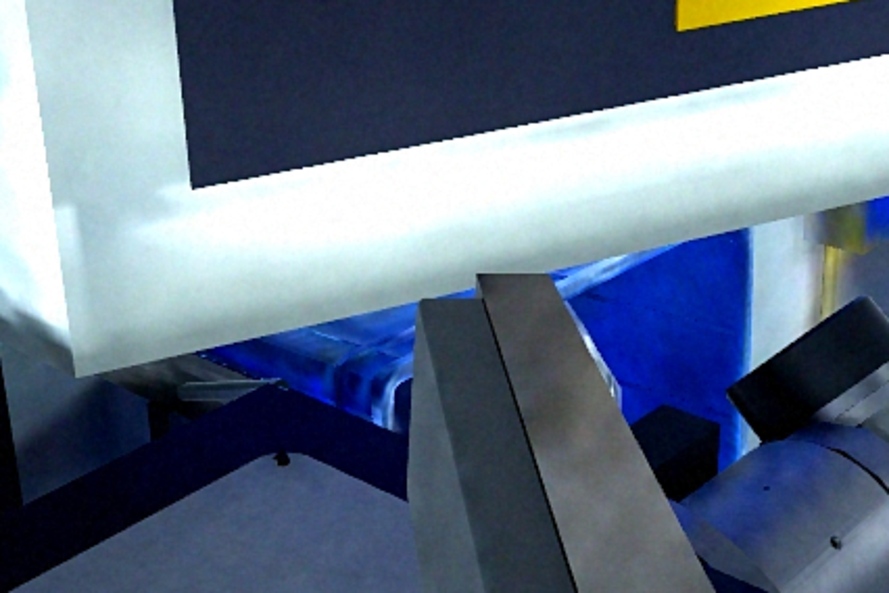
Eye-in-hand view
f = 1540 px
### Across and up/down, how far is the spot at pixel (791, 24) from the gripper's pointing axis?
It's 71 mm to the right and 11 mm down in the gripper's frame.

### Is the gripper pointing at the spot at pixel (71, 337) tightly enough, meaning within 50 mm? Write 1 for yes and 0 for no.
1

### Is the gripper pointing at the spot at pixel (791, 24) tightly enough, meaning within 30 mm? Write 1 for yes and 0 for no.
0

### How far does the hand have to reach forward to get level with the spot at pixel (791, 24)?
The spot at pixel (791, 24) is 105 mm ahead.

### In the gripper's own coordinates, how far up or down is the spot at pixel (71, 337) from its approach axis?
The TCP, moving up or down in the end effector's frame to center on the spot at pixel (71, 337), needs to go 36 mm down.

